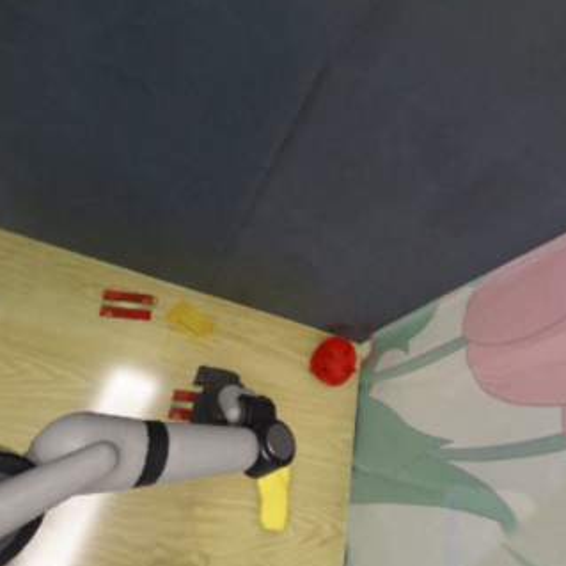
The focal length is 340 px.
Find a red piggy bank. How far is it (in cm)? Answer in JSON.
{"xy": [330, 359], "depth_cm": 73.9}
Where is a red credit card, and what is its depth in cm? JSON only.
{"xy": [116, 302], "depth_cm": 66.1}
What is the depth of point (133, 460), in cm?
31.2
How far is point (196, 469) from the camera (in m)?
0.362
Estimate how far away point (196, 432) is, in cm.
37.3
